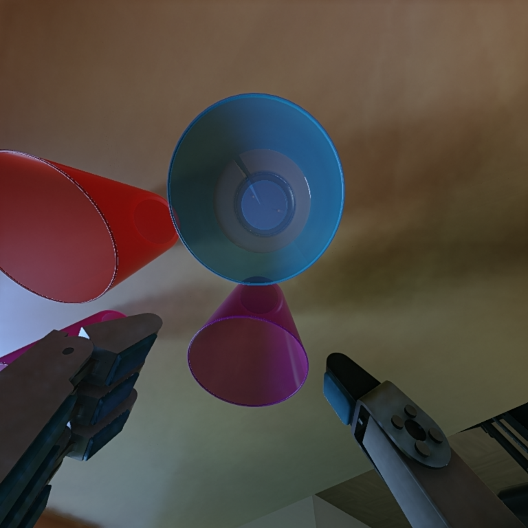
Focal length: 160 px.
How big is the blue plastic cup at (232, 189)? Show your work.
Real size ≈ 8.0 cm
Edge pixels: (167, 189), (344, 189)
Apparent size = 344 - 167 = 177 px
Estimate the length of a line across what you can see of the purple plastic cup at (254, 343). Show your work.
Real size ≈ 7.8 cm
Edge pixels: (189, 369), (296, 328)
Apparent size = √((296 - 189)² + (369 - 328)²) = 115 px
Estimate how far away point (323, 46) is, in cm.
11.5
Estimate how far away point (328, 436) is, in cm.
26.2
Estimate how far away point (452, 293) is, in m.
0.170
